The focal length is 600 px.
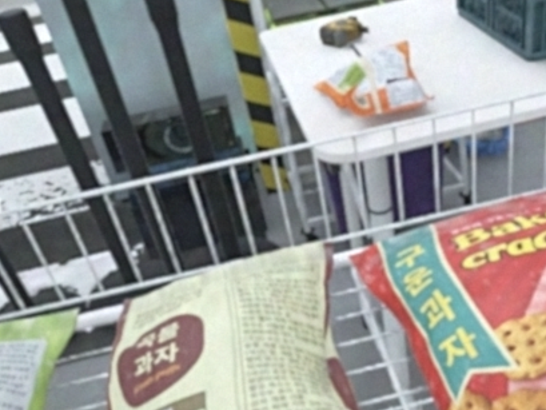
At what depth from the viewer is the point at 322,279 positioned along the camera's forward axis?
37.5 cm

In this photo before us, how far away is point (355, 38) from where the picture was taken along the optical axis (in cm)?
110.9

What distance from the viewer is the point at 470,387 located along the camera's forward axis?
0.881 ft

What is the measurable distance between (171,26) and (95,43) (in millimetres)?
334

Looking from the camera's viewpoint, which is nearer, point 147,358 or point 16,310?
point 147,358

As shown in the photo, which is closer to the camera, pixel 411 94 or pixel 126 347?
pixel 126 347

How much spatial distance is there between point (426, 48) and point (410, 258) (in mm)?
757

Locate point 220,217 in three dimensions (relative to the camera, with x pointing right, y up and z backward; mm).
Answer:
(-146, -35, -1742)

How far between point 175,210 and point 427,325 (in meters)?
1.663

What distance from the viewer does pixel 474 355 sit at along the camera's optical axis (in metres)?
0.275

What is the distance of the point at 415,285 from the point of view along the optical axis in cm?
32.8

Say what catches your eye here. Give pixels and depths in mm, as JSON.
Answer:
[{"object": "barrier post", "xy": [160, 19], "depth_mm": 1451}, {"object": "teal basket", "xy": [518, 8], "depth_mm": 903}]

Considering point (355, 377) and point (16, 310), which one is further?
point (16, 310)

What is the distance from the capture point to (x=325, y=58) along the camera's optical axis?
1.075 metres

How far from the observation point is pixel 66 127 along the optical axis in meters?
1.549

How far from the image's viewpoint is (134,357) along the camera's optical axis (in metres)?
0.316

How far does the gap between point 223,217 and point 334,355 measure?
1.422 m

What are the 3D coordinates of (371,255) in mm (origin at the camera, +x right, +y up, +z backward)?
(63, -32, -382)
